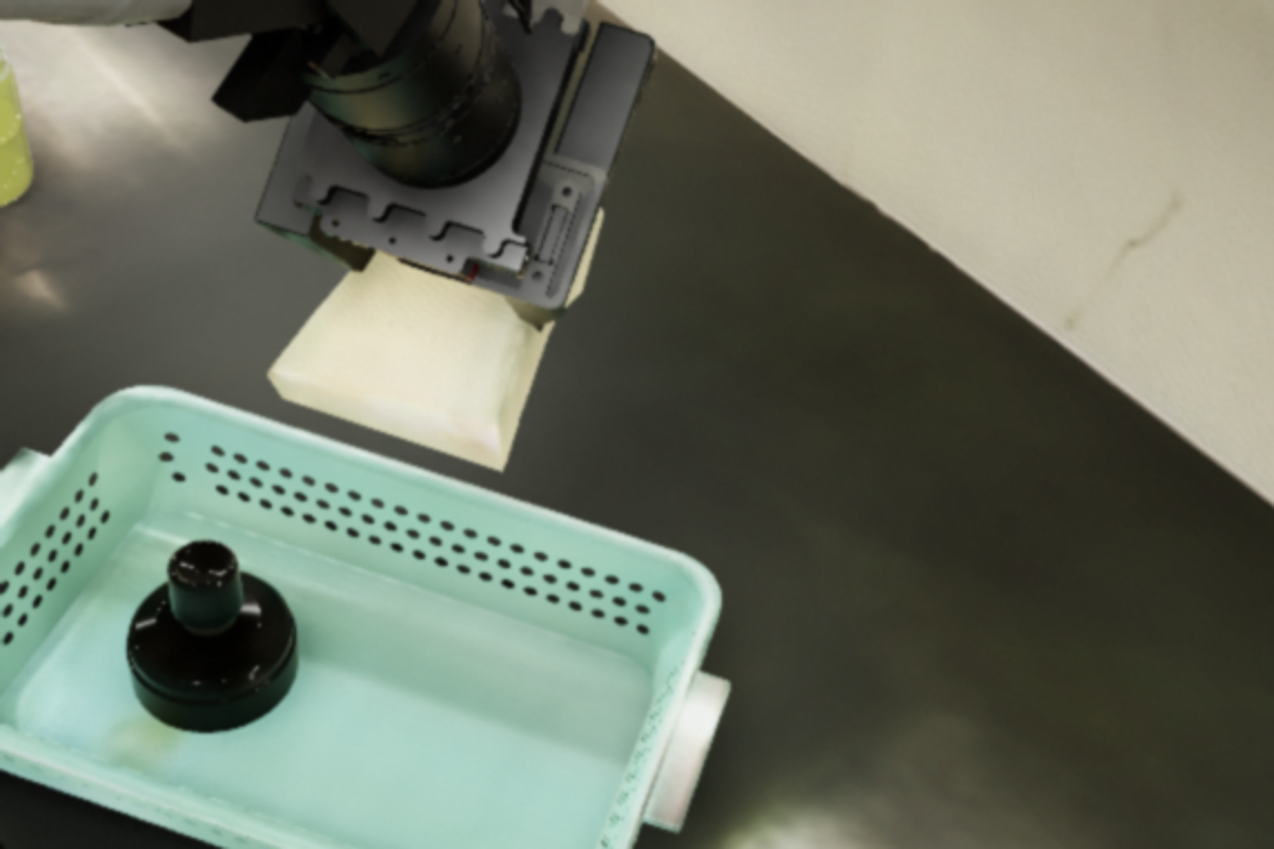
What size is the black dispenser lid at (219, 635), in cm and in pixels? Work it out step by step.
Actual size ≈ 6.8 cm
Endpoints: (150, 714), (268, 581)
Apparent size = √((268 - 150)² + (714 - 581)²) = 178 px
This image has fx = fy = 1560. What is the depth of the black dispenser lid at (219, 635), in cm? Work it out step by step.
Depth = focal length · actual size / apparent size = 1560 · 6.8 / 178 = 59.6 cm
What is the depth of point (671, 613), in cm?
64.6
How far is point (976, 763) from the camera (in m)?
0.667
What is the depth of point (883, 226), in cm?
92.4
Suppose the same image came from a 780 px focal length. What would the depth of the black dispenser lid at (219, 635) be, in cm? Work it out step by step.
Depth = focal length · actual size / apparent size = 780 · 6.8 / 178 = 29.8 cm
